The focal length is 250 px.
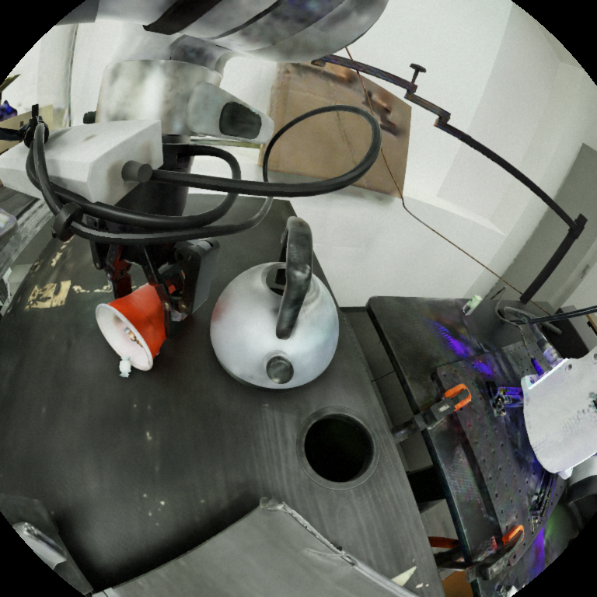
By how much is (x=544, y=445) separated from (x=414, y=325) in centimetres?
26.7

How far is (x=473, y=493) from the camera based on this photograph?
17.6 cm

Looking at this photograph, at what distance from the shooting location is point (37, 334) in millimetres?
186

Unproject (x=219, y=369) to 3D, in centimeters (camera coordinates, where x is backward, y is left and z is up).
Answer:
(-24.2, 8.0, -7.3)

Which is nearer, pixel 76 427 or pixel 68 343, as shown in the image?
pixel 76 427

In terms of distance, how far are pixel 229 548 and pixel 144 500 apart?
0.087 m

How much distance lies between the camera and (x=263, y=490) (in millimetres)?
169

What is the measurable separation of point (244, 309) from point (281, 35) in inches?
7.40

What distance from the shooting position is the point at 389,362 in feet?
4.174

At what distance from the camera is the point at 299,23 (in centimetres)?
5.6

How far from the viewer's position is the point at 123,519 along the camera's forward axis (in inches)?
4.40

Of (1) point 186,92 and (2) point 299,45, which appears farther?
(1) point 186,92

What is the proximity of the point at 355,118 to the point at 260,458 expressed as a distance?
88.7 centimetres

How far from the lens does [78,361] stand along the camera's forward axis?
7.54 inches

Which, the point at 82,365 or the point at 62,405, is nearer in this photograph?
the point at 62,405

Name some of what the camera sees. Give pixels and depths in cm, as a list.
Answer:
- grey kettle (281, 330): 19.3 cm
- red plastic cup (143, 321): 18.7 cm
- orange handled clamp (433, 541): 21.3 cm

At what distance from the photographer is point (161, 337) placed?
0.684 ft

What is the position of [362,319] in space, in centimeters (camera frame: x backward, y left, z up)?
(-145.8, -37.9, -12.2)
